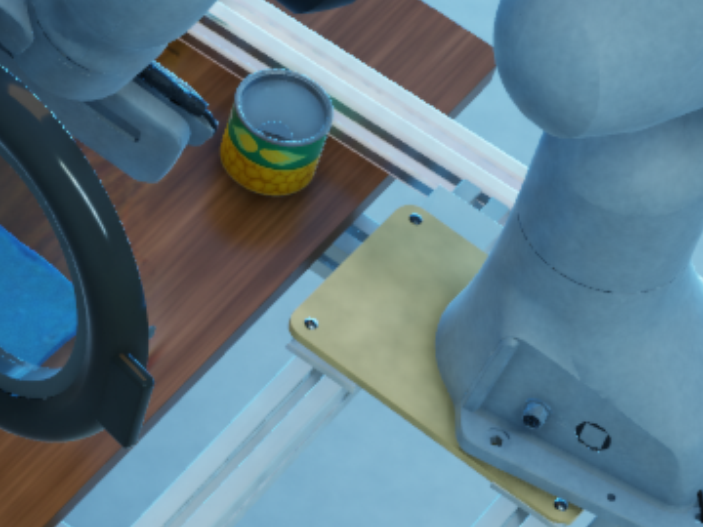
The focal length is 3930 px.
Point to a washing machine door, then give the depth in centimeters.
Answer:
(26, 307), 220.8 centimeters

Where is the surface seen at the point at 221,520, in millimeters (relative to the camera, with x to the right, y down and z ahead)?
(-78, 154, 2350)

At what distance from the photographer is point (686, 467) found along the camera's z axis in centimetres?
237.1

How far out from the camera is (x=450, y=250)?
2504 mm

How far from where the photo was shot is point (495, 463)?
239.8cm

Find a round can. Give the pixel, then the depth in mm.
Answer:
(237, 157), 2555 mm

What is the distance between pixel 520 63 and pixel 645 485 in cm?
36.0

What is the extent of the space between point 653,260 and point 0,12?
40.7 cm

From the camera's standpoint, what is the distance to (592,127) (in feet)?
7.047

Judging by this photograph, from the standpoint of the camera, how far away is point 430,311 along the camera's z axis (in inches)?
97.20

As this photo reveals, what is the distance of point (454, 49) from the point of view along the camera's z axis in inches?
105.95

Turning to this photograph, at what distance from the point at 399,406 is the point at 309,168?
0.717ft

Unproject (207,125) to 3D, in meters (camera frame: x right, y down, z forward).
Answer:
(-0.084, -0.080, 2.299)

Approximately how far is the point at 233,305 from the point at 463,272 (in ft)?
0.486

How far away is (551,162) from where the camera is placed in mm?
2287

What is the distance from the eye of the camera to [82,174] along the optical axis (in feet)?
6.897
